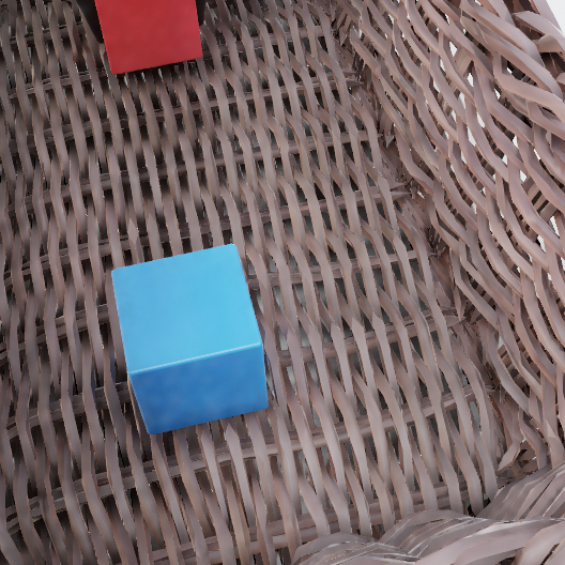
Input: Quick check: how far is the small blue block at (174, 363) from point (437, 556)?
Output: about 73 millimeters
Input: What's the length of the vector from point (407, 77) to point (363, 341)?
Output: about 85 millimeters
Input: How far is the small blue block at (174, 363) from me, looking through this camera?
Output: about 192 millimeters
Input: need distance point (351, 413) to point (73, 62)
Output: about 152 millimeters
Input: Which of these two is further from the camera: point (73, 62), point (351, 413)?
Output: point (73, 62)
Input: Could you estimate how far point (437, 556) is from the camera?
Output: about 142 millimeters
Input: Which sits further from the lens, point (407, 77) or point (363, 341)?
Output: point (407, 77)
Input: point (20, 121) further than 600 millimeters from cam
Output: no
